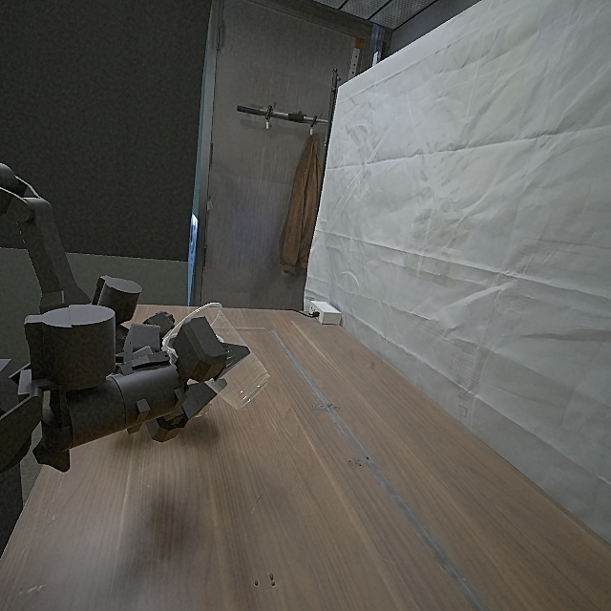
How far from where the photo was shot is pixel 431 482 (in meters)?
0.57

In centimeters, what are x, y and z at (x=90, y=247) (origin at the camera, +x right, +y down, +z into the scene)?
(-125.7, -33.7, 211.8)

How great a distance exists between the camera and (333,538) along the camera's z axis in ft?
1.48

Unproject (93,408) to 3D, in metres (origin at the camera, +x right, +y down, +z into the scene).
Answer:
(-0.196, 0.095, 0.335)

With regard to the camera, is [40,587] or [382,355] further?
[382,355]

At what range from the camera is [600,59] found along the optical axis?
544 mm

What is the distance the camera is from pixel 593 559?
476 mm

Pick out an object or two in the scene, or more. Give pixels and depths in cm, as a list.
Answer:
- white power socket box [325,317]: 127.3 cm

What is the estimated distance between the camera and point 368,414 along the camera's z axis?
743mm

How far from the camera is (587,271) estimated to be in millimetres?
548

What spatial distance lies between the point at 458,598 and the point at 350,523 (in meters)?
0.14

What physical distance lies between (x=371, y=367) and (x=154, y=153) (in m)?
1.84

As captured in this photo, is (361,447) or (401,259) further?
(401,259)

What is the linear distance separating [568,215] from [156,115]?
2128mm

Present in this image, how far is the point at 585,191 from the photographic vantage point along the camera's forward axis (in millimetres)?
555

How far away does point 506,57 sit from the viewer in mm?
695

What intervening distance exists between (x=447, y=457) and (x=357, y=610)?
1.103 ft

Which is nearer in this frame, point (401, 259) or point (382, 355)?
point (401, 259)
